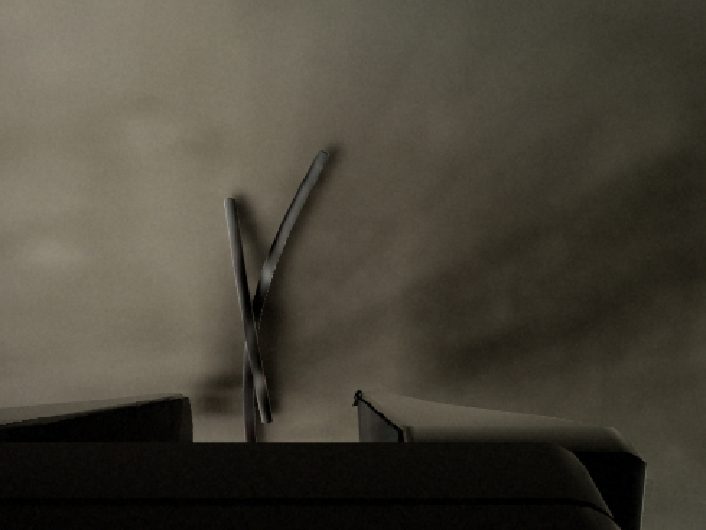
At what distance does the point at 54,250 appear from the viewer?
0.478 feet

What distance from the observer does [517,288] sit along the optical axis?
14.8 cm

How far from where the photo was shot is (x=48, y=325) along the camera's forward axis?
149 mm

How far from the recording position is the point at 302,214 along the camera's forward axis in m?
0.145

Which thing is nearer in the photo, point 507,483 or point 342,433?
point 507,483

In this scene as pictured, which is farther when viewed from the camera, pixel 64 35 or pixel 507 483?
pixel 64 35

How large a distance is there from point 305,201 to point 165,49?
0.034 m

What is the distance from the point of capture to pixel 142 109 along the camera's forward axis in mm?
140

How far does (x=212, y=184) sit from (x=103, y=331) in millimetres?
34

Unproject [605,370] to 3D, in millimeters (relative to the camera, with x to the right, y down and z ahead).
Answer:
(47, 19, 152)

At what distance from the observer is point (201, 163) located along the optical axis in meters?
0.142

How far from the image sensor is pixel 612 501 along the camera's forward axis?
6.6cm

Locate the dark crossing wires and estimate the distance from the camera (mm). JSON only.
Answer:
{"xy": [251, 335], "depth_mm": 145}

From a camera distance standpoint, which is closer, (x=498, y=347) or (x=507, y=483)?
(x=507, y=483)

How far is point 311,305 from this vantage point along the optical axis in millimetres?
149

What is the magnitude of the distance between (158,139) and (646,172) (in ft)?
0.277

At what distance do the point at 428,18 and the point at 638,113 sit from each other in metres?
0.040

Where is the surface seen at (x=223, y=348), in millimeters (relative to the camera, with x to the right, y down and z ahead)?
(-24, 15, 151)
